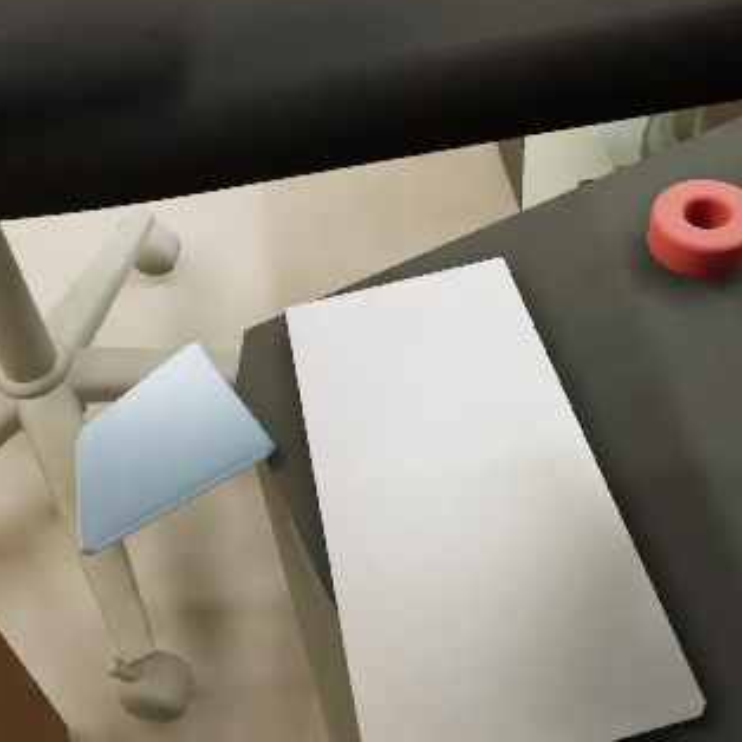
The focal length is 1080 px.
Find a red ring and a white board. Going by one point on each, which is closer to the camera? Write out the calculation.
Red ring: pixel (679, 228), depth ~ 35.6 cm
White board: pixel (502, 627), depth ~ 28.0 cm
Comparison: 28.0 < 35.6
Closer to the camera: white board
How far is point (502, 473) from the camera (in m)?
0.311
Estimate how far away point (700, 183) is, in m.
0.369
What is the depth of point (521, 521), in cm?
30.0
